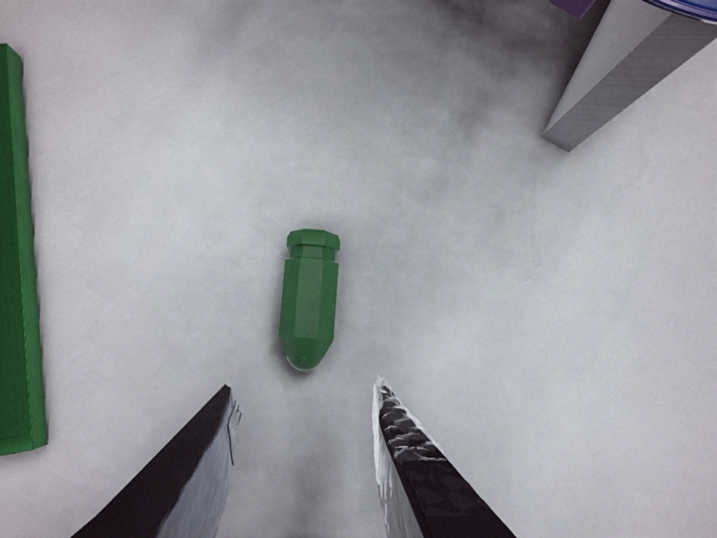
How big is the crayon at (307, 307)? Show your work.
Actual span ≈ 4.3 cm
Endpoints: (303, 370), (313, 229)
Apparent span = √((313 − 303)² + (370 − 229)²) = 141 px
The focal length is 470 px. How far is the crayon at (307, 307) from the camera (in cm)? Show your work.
Distance = focal length × actual span / apparent span = 470 × 4.3 / 141 = 14.3 cm
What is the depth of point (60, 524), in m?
0.141
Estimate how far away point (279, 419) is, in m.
0.151
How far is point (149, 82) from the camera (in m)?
0.166
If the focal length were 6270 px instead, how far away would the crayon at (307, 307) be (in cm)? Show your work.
Distance = focal length × actual span / apparent span = 6270 × 4.3 / 141 = 191.2 cm
